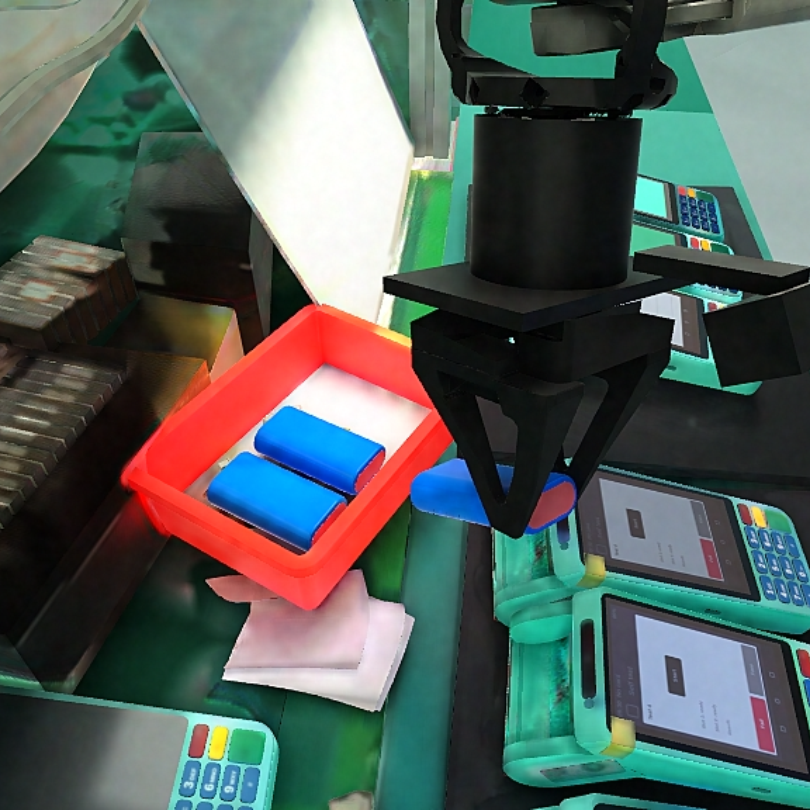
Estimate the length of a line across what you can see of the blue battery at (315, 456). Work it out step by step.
True span ≈ 3.4 cm
Opposite edges: (307, 475), (331, 423)
Apparent span = sqrt((331 - 307)^2 + (475 - 423)^2) = 57 px
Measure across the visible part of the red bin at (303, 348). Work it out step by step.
True span ≈ 16.8 cm
Opposite edges: (209, 554), (392, 330)
Apparent span = sqrt((392 - 209)^2 + (554 - 330)^2) = 289 px
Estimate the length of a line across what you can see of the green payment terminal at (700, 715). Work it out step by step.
True span ≈ 7.7 cm
Opposite edges: (695, 787), (709, 616)
Apparent span = sqrt((709 - 695)^2 + (787 - 616)^2) = 172 px
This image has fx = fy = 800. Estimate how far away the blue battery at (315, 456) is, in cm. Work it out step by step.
Depth = focal length * true span / apparent span = 800 * 3.4 / 57 = 47.7 cm
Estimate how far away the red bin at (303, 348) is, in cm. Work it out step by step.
Depth = focal length * true span / apparent span = 800 * 16.8 / 289 = 46.5 cm
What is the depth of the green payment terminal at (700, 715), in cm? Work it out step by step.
Depth = focal length * true span / apparent span = 800 * 7.7 / 172 = 35.8 cm
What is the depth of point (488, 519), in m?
0.316
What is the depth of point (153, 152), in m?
0.593
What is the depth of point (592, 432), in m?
0.320
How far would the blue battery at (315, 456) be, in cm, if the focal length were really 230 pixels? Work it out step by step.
Depth = focal length * true span / apparent span = 230 * 3.4 / 57 = 13.7 cm
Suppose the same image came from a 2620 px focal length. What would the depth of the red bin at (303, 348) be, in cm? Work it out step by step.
Depth = focal length * true span / apparent span = 2620 * 16.8 / 289 = 152.3 cm
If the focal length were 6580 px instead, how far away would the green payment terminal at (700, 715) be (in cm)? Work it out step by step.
Depth = focal length * true span / apparent span = 6580 * 7.7 / 172 = 294.6 cm
